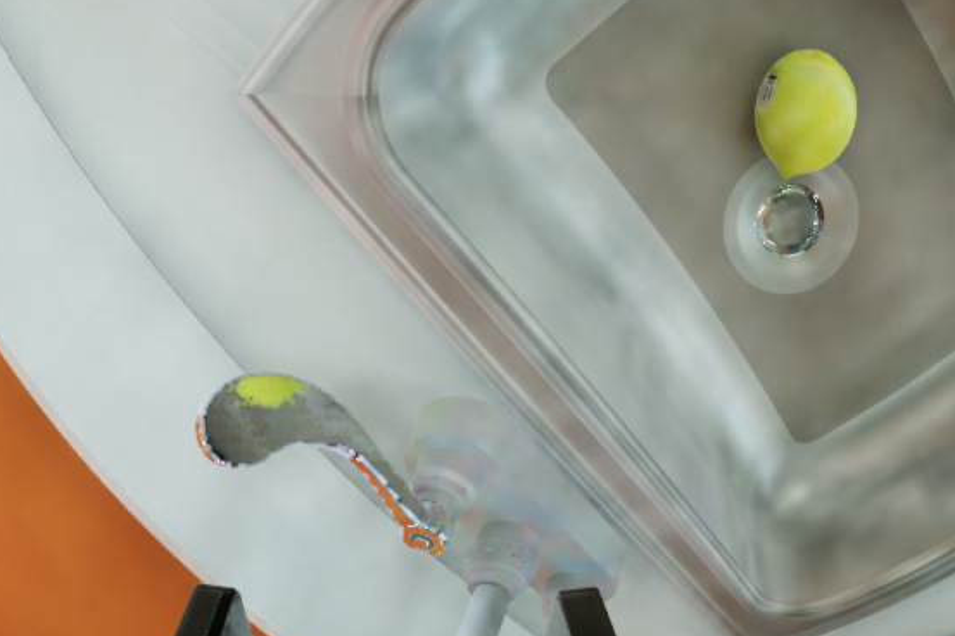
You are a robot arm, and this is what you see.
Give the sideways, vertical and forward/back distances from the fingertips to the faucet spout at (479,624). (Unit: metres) right: 0.032 meters, down: 0.114 meters, forward: 0.085 meters
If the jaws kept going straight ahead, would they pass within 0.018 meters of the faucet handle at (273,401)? no
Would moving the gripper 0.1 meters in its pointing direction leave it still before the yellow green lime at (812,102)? yes
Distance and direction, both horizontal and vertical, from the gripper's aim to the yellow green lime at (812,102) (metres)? right: 0.184 meters, up: 0.101 meters
